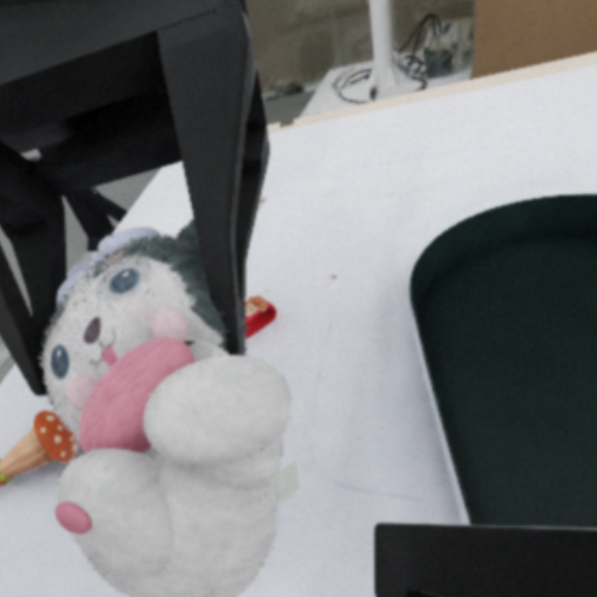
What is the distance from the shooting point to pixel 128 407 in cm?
8.2

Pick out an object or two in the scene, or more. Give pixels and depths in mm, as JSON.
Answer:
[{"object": "red strap keychain", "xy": [36, 451], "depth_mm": 247}]

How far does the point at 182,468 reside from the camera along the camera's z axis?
0.081 metres

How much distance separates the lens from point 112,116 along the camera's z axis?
150mm

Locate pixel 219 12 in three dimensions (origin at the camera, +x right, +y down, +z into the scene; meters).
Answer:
(-0.019, -0.062, 0.105)

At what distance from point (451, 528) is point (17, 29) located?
137mm

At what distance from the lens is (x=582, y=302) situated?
0.293 m

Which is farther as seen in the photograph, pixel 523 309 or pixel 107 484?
pixel 523 309

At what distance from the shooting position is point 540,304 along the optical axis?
0.977 feet

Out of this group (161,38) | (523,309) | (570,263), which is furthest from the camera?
(570,263)

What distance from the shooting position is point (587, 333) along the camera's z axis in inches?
10.88

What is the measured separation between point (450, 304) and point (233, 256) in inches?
8.56

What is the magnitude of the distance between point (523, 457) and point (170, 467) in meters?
0.193

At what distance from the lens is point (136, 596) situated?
7.7cm

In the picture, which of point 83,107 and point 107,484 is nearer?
point 107,484

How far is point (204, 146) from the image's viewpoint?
11.0cm

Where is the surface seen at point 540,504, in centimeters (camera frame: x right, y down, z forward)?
(9.4, 8.5, 21.1)

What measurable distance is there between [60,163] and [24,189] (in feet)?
0.051
